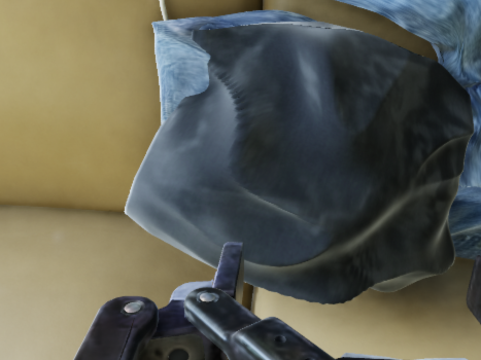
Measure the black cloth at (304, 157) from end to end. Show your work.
True size ≈ 19.5 cm
Opposite edges: (171, 113), (451, 206)
Size in pixels = √((451 - 171)² + (206 - 113)²) = 295 px
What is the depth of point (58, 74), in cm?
31.7
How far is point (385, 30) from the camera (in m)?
0.30
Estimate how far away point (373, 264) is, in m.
0.27
